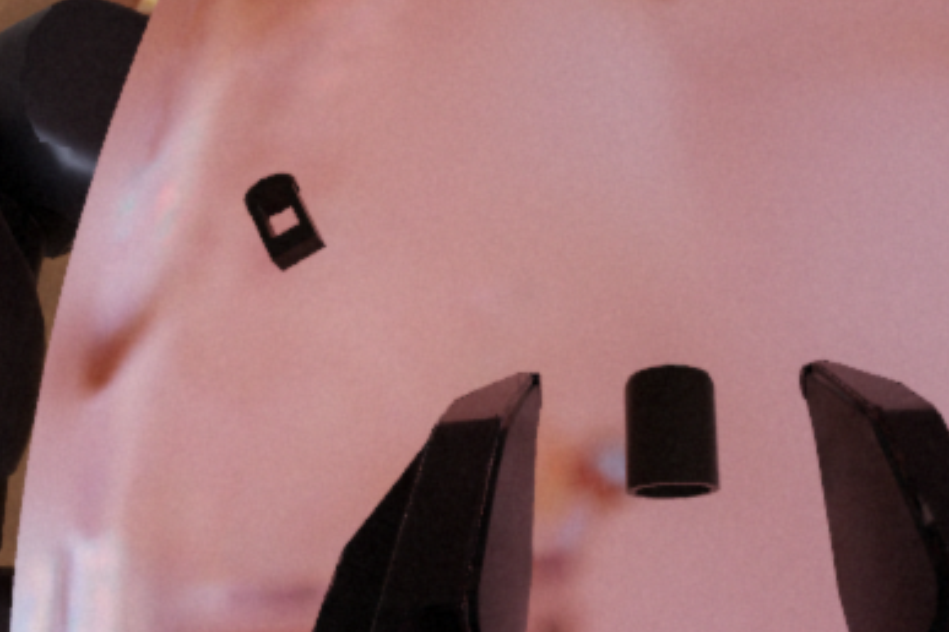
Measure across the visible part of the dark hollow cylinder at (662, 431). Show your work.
Actual span ≈ 1.4 cm
Edge pixels: (625, 433), (717, 430)
Span in pixels = √((717 - 625)² + (433 - 430)²) = 92 px
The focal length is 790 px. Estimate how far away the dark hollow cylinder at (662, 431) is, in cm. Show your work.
Distance = focal length × actual span / span in pixels = 790 × 1.4 / 92 = 12.0 cm
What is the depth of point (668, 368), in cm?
12.1
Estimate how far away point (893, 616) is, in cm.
6.6
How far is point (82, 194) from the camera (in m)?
0.253
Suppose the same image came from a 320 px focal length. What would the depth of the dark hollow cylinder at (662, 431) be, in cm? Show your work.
Distance = focal length × actual span / span in pixels = 320 × 1.4 / 92 = 4.9 cm
